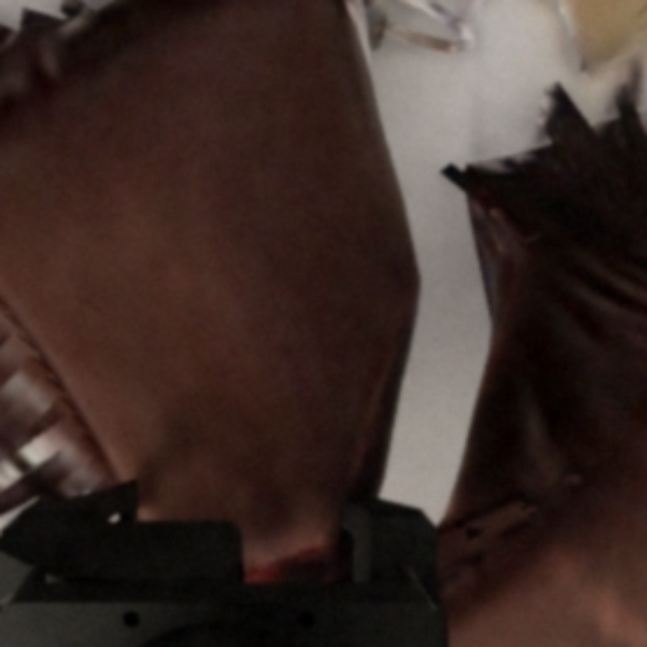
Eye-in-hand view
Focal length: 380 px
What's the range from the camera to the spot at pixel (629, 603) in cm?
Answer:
18.0 centimeters
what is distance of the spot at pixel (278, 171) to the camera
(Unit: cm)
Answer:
11.6 centimeters
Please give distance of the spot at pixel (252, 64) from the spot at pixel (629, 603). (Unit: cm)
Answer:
22.8 centimeters
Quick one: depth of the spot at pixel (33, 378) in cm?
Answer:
14.6 centimeters
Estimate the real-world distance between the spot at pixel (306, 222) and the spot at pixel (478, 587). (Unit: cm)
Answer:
14.5 centimeters
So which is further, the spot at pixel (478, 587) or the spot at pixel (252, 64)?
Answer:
The spot at pixel (478, 587)
